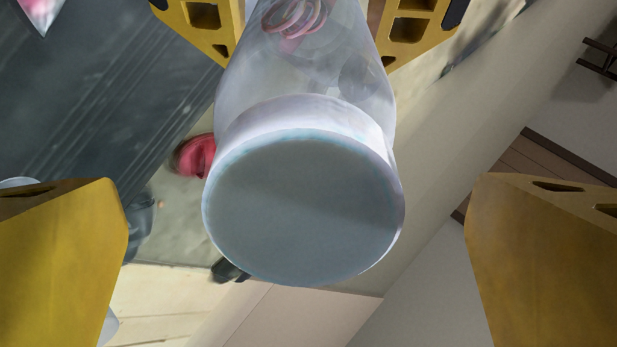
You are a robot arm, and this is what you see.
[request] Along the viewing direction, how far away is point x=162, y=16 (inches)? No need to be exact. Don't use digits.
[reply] five inches
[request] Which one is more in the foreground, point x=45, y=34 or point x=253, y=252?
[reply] point x=253, y=252
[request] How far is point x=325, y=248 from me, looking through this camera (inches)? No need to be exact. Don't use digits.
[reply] three inches
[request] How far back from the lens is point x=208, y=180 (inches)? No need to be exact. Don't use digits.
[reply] three inches
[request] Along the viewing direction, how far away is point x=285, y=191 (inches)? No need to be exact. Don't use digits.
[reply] three inches
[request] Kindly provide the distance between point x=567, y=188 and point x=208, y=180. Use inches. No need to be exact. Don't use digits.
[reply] two inches
